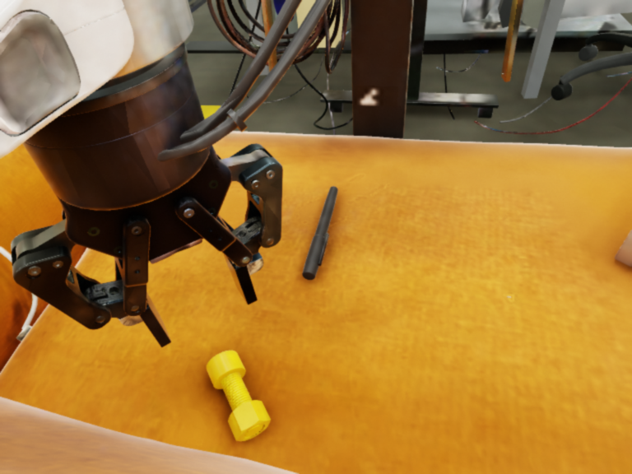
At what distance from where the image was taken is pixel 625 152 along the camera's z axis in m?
0.540

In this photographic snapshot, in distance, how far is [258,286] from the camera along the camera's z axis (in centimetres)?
43.3

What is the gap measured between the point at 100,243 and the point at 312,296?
0.238m

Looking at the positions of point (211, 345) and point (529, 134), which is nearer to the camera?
point (211, 345)

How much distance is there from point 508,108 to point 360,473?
149.0 centimetres

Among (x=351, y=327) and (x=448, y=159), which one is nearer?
(x=351, y=327)

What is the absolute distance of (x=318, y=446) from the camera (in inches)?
12.90

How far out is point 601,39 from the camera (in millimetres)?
1615

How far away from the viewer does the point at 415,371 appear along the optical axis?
357mm

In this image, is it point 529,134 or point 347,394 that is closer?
point 347,394

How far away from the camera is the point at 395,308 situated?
0.401 metres

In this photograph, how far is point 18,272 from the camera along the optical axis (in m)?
0.193

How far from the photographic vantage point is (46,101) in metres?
0.117

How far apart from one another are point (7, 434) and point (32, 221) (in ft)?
1.149

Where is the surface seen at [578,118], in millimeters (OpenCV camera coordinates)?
(868, -394, 1419)

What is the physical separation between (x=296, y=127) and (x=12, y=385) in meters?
1.266

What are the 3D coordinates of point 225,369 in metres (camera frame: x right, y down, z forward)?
(-0.073, 0.106, 0.343)
